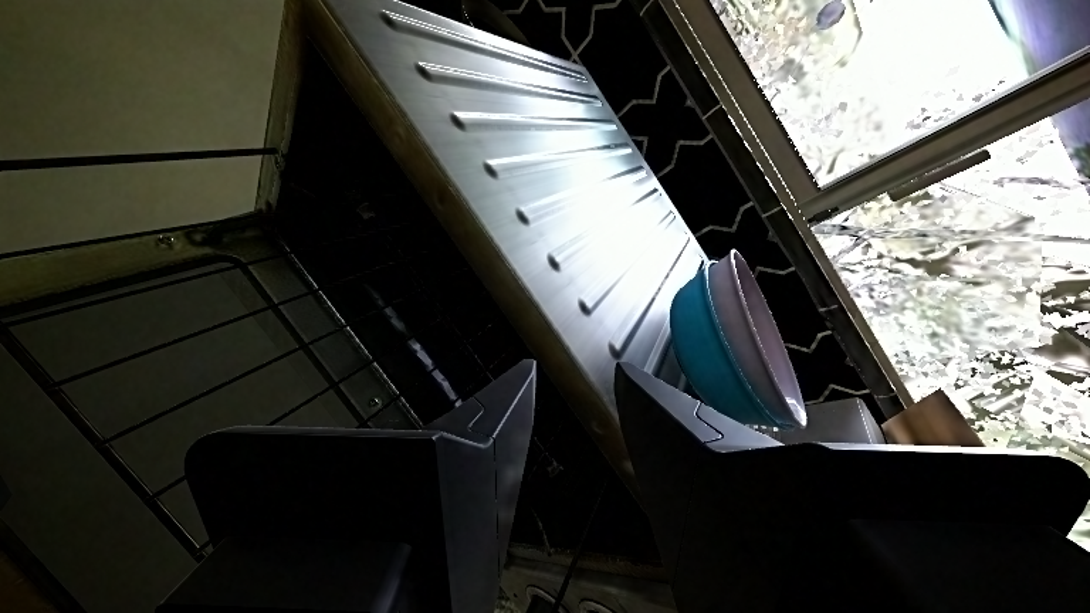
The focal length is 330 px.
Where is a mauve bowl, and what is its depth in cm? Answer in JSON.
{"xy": [754, 362], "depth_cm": 16.9}
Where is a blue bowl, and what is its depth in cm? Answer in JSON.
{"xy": [708, 358], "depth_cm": 18.6}
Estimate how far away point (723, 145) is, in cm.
43.5
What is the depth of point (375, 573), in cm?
3.5
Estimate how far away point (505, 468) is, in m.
0.067
